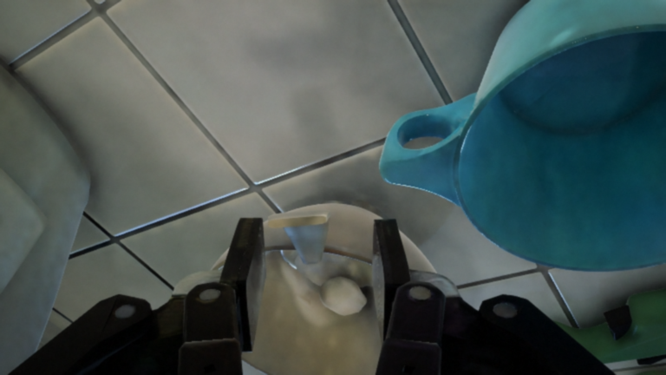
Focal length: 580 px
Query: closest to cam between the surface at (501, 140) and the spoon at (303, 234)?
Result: spoon at (303, 234)
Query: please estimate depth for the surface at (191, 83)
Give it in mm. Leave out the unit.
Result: 262
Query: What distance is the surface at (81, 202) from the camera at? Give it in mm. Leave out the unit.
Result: 303
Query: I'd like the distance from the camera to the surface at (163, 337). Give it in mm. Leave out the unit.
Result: 130
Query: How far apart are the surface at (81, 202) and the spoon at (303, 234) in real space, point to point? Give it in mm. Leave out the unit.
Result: 180
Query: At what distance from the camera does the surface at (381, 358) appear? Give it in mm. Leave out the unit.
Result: 111
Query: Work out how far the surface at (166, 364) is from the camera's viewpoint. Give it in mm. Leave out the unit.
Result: 133
